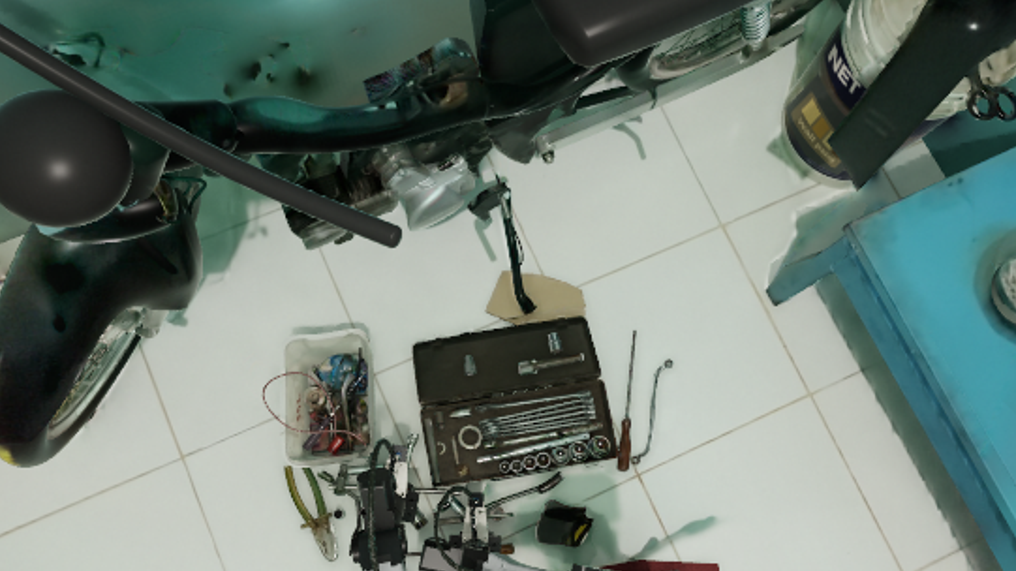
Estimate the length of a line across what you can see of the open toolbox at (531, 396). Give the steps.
True span ~ 40.8 cm
Opposite edges: (418, 414), (604, 386)
Span in the image = sqrt((604 - 418)**2 + (414 - 386)**2) = 188 px
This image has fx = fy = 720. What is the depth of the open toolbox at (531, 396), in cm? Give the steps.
Depth = focal length * true span / span in the image = 720 * 40.8 / 188 = 156.3 cm
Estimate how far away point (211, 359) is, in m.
1.556
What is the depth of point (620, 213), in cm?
167.5
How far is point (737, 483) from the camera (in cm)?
155.7
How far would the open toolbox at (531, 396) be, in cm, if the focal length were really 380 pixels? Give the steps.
Depth = focal length * true span / span in the image = 380 * 40.8 / 188 = 82.5 cm
